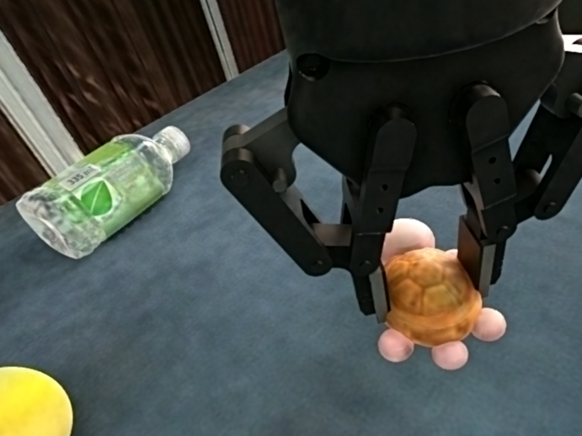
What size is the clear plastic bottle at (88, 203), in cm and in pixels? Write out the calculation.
True size ≈ 14.4 cm
Edge pixels: (38, 235), (174, 150)
Apparent size = √((174 − 38)² + (235 − 150)²) = 160 px
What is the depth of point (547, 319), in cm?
23.3
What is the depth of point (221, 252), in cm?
33.2
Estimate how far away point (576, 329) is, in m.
0.226
